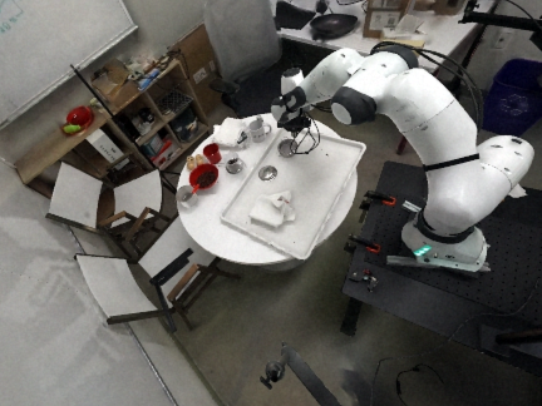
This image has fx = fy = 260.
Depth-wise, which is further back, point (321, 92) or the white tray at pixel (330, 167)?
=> white tray at pixel (330, 167)
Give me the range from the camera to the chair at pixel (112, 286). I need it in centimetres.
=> 120.9
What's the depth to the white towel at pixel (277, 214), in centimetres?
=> 114.6
